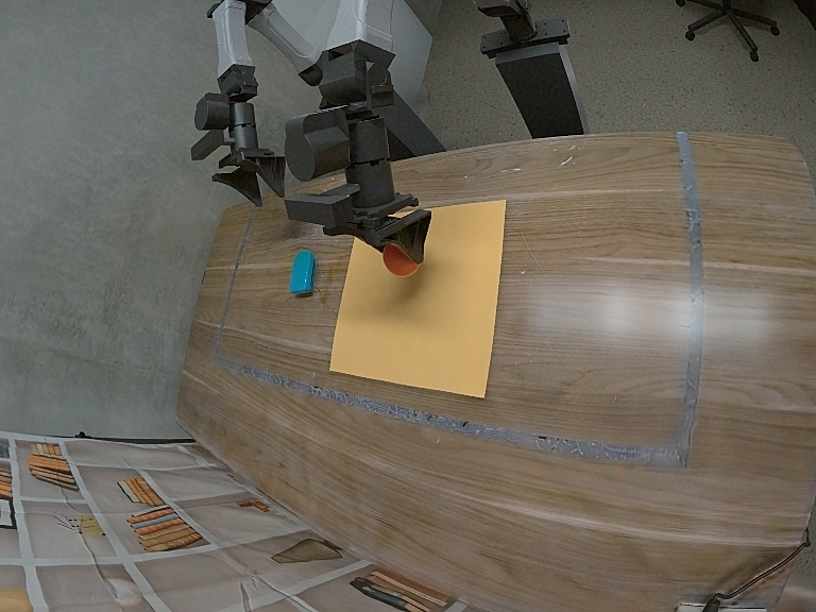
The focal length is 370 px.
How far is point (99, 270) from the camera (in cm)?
77.9
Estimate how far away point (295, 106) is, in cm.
131.6
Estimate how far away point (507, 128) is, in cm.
161.8
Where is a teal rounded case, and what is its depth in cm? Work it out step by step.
Pixel: (304, 259)
Endpoints: (300, 293), (306, 249)
Size in pixels = √((306 − 300)² + (293 − 249)²) = 44 px
Physical size ≈ 9.3 cm
Depth = focal length × physical size ÷ size in pixels = 370 × 9.3 ÷ 44 = 78.2 cm
